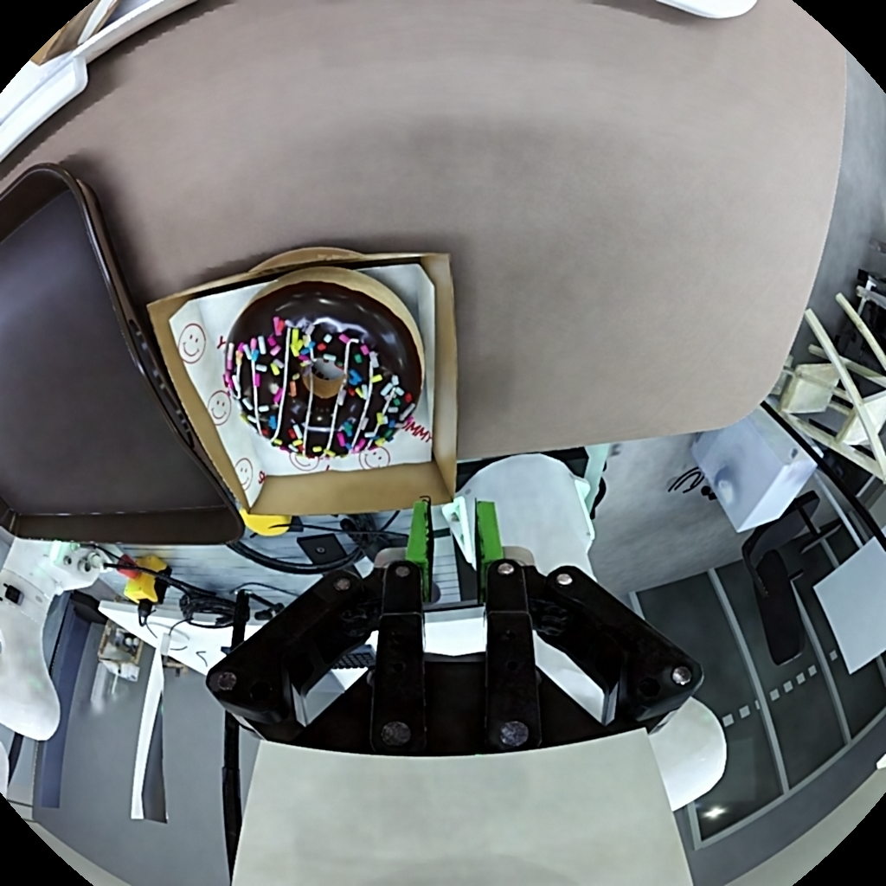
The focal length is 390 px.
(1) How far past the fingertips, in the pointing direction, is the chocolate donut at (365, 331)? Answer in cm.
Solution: 1.5 cm more.
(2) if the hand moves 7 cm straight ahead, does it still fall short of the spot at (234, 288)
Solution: Nope.
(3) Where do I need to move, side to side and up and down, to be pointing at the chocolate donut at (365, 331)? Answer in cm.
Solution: It needs 3.4 cm left and 7.8 cm up.
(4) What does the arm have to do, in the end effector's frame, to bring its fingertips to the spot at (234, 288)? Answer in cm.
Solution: It's 10.4 cm left, 10.0 cm up and 3.8 cm forward in the gripper's frame.
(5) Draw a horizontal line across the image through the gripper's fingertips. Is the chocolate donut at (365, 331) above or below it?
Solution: The chocolate donut at (365, 331) appears above the gripper's fingertips in the image.
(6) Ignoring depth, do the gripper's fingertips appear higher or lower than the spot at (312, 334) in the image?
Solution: The gripper's fingertips are lower in the image.
